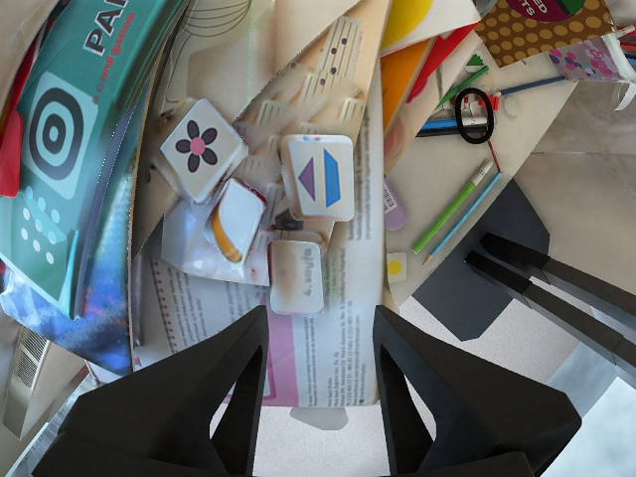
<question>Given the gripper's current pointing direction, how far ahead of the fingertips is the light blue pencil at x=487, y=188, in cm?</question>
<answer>26.5</answer>
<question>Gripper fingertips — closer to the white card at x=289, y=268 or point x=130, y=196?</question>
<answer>white card at x=289, y=268</answer>
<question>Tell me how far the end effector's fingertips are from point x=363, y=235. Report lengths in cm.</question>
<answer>4.9</answer>
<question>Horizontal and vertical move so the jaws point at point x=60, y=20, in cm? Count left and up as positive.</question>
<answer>12.1, 13.0</answer>
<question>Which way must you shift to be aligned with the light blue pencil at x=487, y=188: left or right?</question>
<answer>right</answer>
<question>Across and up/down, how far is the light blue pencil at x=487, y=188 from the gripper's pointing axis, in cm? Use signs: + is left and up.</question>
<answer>-21.4, -1.4</answer>
